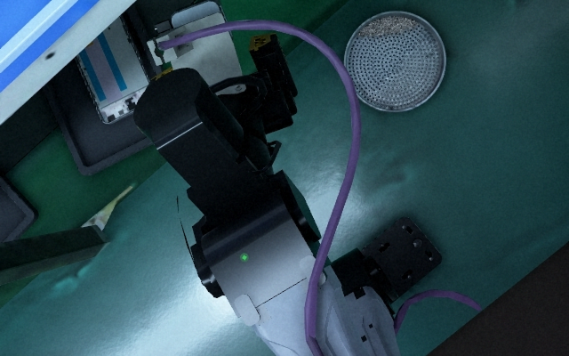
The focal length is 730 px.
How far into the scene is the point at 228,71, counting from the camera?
I'd say 58.8 cm.
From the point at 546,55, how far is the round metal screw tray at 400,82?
approx 16.8 cm
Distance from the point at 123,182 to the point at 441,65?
Roughly 41.4 cm in a straight line.
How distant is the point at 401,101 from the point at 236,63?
My estimate is 32.3 cm.
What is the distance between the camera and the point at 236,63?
58.4 cm or so.
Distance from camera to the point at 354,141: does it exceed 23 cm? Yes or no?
yes
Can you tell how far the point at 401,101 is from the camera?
85.4 cm, roughly.
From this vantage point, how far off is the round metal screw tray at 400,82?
Its depth is about 85.4 cm.
